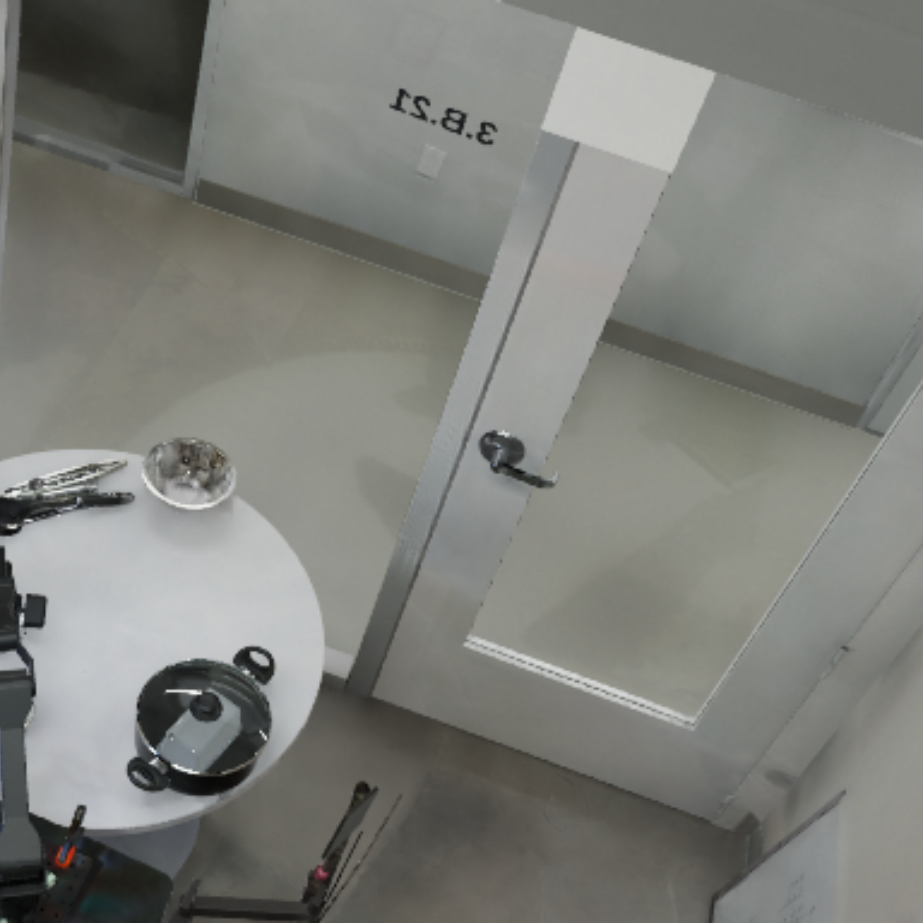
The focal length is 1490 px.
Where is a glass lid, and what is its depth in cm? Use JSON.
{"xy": [195, 727], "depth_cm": 265.4}
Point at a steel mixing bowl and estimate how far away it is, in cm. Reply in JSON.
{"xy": [167, 467], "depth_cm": 319.8}
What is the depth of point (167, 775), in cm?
264.5
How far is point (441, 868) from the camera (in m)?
3.512
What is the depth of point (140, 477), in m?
3.200
